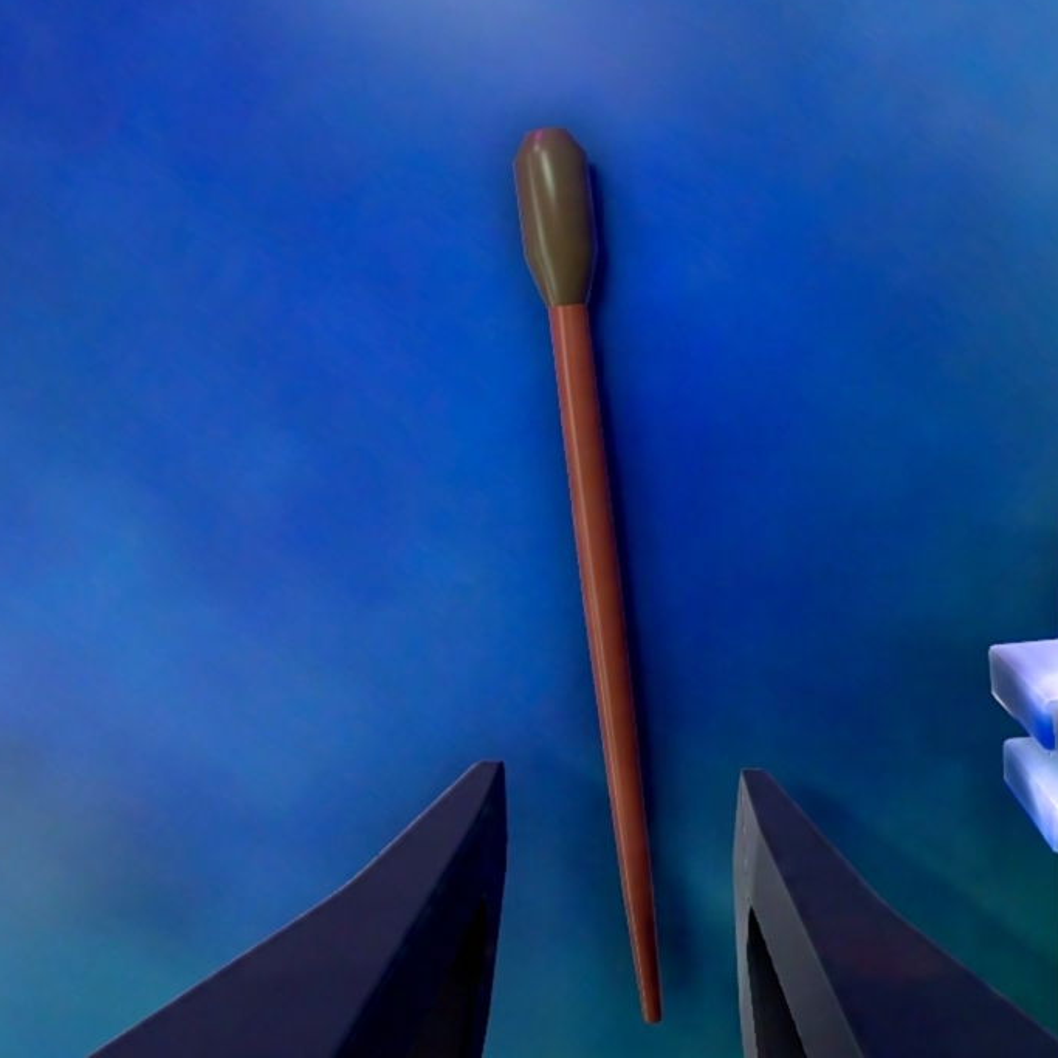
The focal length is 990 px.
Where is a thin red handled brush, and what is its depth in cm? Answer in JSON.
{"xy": [553, 211], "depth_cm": 11.3}
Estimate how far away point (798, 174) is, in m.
0.120
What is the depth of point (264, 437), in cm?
12.7
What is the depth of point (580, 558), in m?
0.124
